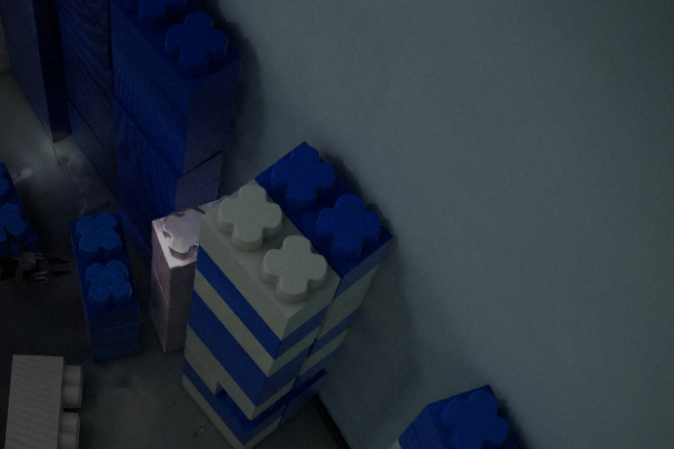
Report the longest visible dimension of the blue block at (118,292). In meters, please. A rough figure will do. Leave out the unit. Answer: 0.3
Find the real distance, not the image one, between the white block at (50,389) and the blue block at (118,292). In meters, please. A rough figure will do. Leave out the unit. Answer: 0.5
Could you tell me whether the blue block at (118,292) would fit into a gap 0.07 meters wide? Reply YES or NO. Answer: NO
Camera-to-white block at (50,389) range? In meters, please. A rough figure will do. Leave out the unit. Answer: 3.8
